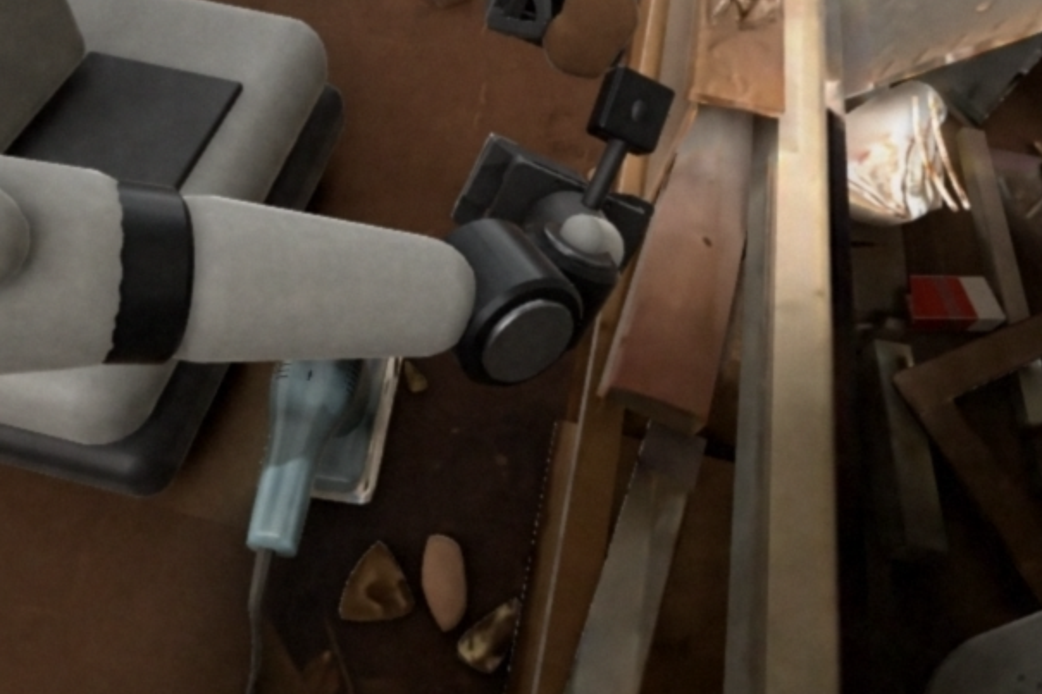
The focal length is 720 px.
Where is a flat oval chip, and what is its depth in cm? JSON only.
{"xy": [436, 570], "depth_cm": 59.9}
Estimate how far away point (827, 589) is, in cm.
43.2
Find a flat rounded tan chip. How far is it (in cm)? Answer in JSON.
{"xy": [588, 21], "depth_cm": 50.7}
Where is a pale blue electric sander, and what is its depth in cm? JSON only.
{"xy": [347, 426], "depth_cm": 62.8}
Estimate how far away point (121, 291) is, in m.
0.22
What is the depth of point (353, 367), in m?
0.58
